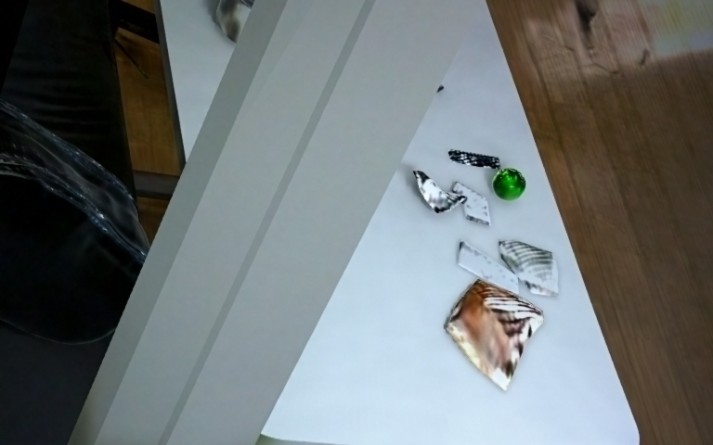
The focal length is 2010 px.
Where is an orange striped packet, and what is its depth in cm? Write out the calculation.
Position in the image: (501, 337)
Edges: (453, 311), (523, 349)
Apparent size = √((523 − 453)² + (349 − 311)²) = 80 px
Actual size ≈ 14.3 cm
Depth = focal length × actual size / apparent size = 2010 × 14.3 / 80 = 359.3 cm
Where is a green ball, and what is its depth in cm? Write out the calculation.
Position in the image: (510, 185)
Edges: (492, 184), (525, 184)
Apparent size = 525 − 492 = 33 px
Actual size ≈ 6.4 cm
Depth = focal length × actual size / apparent size = 2010 × 6.4 / 33 = 389.8 cm
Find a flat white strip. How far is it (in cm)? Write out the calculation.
Position in the image: (480, 267)
Edges: (458, 250), (518, 289)
Apparent size = √((518 − 458)² + (289 − 250)²) = 72 px
Actual size ≈ 13.3 cm
Depth = focal length × actual size / apparent size = 2010 × 13.3 / 72 = 371.3 cm
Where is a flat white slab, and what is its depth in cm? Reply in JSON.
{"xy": [477, 210], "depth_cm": 383.1}
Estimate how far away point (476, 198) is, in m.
3.854
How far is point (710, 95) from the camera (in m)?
5.757
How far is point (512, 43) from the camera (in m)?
5.605
